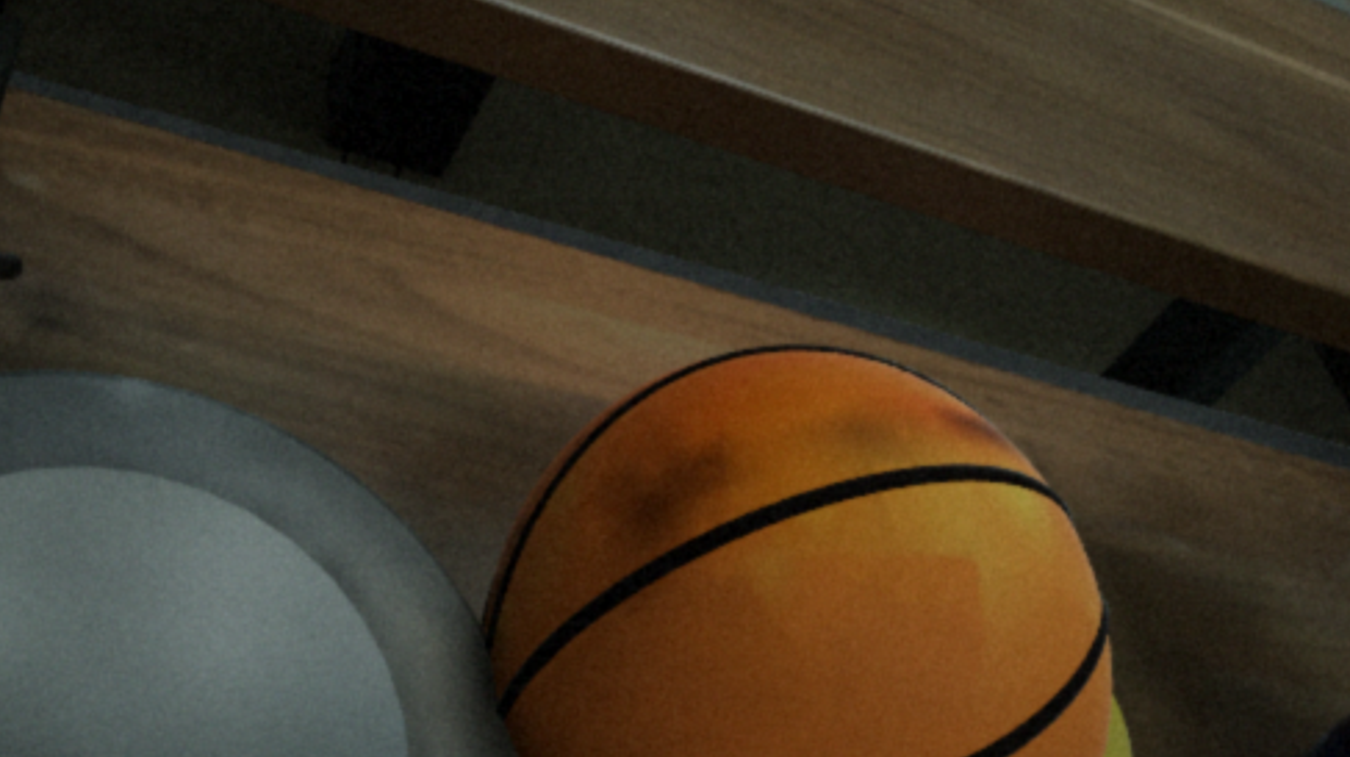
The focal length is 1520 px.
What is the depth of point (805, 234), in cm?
204.1
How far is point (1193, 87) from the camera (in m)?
0.627
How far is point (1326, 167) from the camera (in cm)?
63.3
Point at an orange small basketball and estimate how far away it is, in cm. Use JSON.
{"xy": [824, 658], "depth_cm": 24.0}
